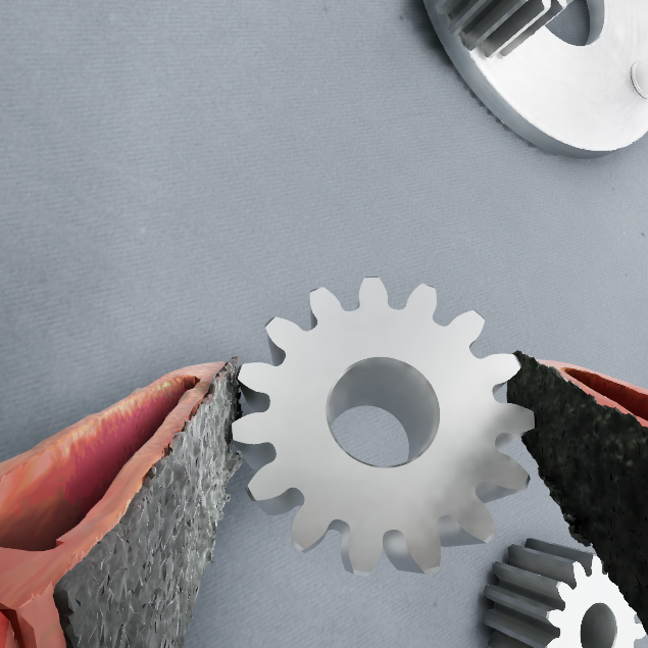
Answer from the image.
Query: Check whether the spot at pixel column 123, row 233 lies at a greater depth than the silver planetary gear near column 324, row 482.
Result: yes
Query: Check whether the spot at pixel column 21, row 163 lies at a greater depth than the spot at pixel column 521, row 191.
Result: no
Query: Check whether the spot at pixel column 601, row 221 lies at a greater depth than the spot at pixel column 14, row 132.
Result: yes
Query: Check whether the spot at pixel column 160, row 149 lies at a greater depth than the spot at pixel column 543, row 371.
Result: yes
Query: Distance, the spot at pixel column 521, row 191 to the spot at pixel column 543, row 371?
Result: about 145 mm
